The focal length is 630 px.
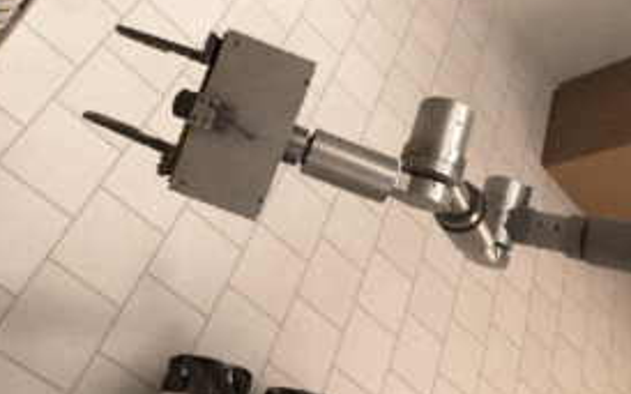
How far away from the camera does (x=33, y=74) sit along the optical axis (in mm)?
1358

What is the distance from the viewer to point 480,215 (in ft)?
2.30

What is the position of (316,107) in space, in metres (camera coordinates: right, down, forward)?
(0.002, -0.280, 1.927)

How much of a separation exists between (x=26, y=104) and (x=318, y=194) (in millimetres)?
838

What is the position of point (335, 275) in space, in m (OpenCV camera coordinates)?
(0.054, 0.219, 1.821)

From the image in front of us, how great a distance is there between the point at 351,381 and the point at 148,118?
894 mm

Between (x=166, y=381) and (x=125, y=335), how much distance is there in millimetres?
140

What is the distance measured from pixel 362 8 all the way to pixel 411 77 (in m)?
0.31

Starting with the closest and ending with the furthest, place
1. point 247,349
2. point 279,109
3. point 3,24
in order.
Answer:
point 279,109 < point 3,24 < point 247,349

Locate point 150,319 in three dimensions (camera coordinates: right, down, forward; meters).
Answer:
(-0.369, 0.269, 1.423)

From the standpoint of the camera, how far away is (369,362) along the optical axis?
183.4 centimetres

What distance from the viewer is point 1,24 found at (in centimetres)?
83.6

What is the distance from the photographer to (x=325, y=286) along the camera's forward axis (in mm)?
1788

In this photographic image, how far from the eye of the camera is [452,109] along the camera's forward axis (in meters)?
0.57

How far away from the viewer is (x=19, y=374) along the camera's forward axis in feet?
4.01

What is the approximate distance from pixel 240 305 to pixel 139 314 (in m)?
0.27

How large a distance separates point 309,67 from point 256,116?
62mm

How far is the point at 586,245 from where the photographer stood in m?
0.81

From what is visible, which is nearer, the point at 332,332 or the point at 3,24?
the point at 3,24

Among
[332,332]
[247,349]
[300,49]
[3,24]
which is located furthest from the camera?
[300,49]

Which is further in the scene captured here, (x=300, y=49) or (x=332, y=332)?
(x=300, y=49)

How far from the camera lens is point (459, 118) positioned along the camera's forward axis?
57.3cm

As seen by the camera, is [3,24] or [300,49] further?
[300,49]
